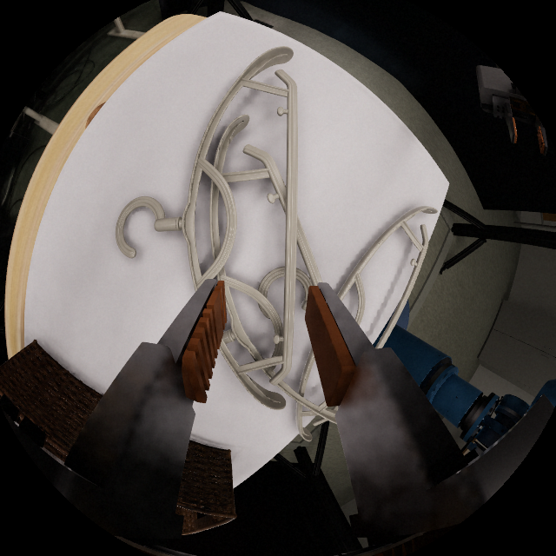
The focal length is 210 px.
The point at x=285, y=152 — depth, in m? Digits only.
0.203
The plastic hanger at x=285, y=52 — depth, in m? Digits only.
0.134
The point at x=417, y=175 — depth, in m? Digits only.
0.249
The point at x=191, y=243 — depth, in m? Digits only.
0.180
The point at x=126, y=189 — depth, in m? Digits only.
0.170
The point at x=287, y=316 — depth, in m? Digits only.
0.196
